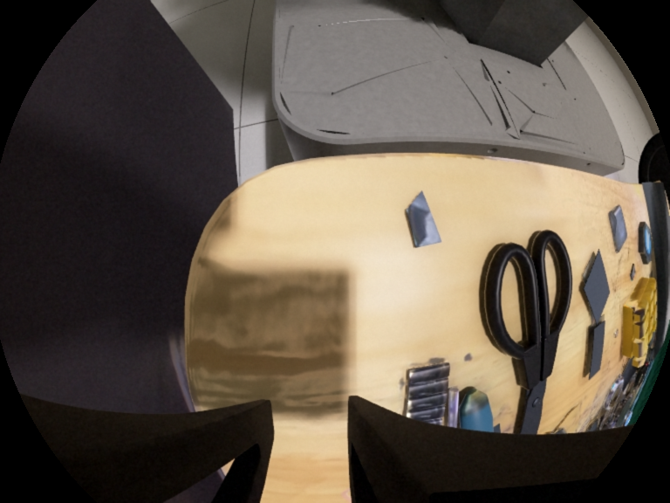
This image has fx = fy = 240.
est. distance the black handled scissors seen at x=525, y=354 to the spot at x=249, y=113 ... 50.2 cm
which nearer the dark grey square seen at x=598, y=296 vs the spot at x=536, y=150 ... The dark grey square seen at x=598, y=296
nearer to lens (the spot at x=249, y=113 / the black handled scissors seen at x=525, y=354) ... The black handled scissors seen at x=525, y=354
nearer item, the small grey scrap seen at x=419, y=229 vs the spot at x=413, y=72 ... The small grey scrap seen at x=419, y=229
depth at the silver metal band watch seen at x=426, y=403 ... 8.6 cm
